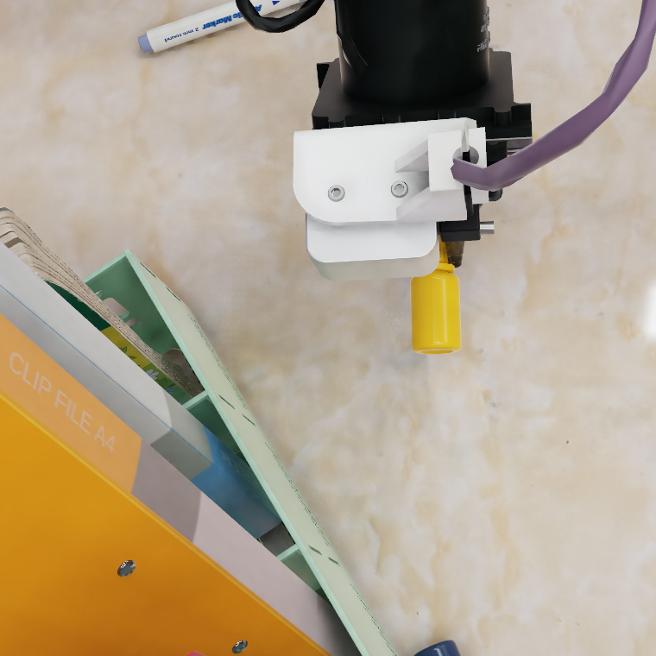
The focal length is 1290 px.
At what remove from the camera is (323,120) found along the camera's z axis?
47.3 centimetres

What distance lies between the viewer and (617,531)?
59.5 centimetres

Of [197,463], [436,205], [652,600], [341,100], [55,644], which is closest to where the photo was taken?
[436,205]

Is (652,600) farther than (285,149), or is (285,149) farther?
(285,149)

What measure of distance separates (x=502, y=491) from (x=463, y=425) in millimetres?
37

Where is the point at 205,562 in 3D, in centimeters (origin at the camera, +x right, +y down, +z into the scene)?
(-4.3, 8.3, 45.1)

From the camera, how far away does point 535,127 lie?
0.665 meters

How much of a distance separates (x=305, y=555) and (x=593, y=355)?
0.602ft

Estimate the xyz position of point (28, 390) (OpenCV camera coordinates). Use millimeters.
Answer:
(-85, 18, 364)

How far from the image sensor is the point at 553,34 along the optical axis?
679 mm

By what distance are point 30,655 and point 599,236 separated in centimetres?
35.3

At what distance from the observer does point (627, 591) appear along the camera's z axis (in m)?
0.586

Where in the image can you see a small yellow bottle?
[438,337]

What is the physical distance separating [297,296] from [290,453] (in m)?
0.083

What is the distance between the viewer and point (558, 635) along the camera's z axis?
1.925ft

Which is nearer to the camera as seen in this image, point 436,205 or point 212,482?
point 436,205

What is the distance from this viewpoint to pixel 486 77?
48.6 centimetres

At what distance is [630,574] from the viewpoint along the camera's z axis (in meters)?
0.588

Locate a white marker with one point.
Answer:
[192,31]
